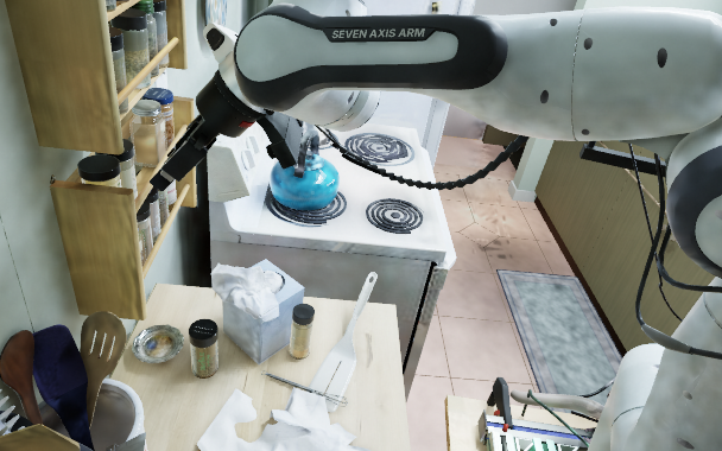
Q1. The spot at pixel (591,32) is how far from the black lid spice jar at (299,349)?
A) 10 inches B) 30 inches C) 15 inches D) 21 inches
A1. B

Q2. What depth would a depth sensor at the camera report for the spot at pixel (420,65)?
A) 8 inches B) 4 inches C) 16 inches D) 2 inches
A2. C

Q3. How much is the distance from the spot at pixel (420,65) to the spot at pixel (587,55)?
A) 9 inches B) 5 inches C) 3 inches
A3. B

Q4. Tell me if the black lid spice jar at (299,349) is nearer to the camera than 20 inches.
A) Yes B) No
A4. B

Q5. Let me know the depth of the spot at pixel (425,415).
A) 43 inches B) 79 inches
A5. B

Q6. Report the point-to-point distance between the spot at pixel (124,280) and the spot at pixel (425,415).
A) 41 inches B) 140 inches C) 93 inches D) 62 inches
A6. D

